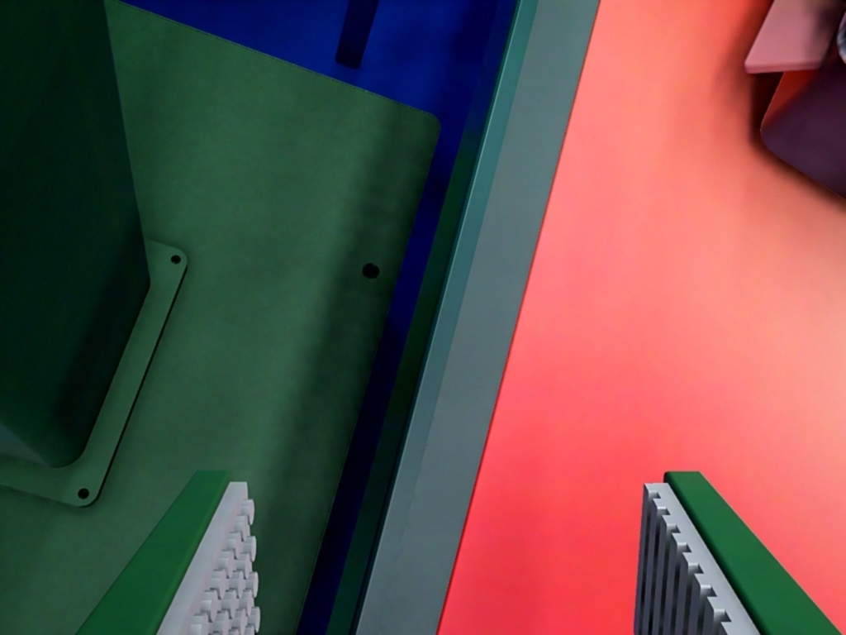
Question: What's the forward offset of the point at (431, 412) from the fingertips along the tool axis?
Answer: Roughly 6cm ahead of the tips.

Question: Distance the end effector must still advance to come level with the point at (496, 376)?
Answer: Looks like 7cm.

Question: Distance the end effector must still advance to come level with the point at (544, 336)?
Answer: 8cm or so.

Question: Move the jaws to point at the point at (544, 336): how far each way?
Answer: Just 2cm to the right and 1cm up.

